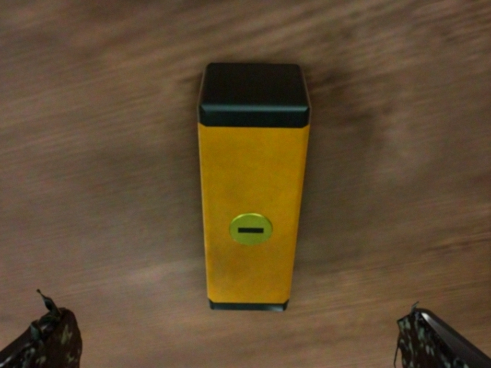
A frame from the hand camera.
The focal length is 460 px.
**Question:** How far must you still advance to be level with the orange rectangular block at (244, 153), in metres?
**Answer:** 0.026 metres.

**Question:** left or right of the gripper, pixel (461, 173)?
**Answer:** Right.

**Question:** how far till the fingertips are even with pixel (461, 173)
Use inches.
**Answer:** 2.1 inches.

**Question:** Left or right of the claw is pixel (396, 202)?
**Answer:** Right.

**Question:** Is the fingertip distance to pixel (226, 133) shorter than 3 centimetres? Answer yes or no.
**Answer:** No.

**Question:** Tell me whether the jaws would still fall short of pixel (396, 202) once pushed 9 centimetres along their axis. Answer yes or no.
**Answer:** No.

